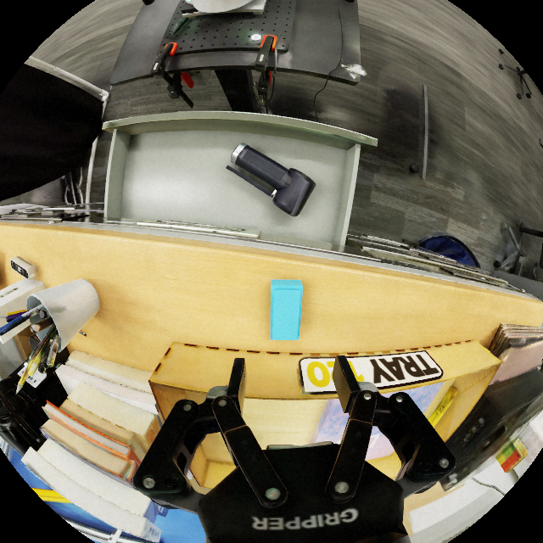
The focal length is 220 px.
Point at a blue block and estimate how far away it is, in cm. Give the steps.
Pixel: (280, 327)
Endpoints: (286, 279), (286, 340)
Span in pixels = 340 - 279 = 61 px
True span ≈ 6.4 cm
Depth = focal length * true span / span in pixels = 220 * 6.4 / 61 = 23.1 cm
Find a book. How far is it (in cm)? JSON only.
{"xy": [114, 376], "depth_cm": 25.9}
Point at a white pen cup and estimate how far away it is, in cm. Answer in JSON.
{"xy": [72, 306], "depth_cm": 18.8}
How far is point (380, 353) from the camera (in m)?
0.261
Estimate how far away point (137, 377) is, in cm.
26.7
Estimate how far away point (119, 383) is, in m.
0.251
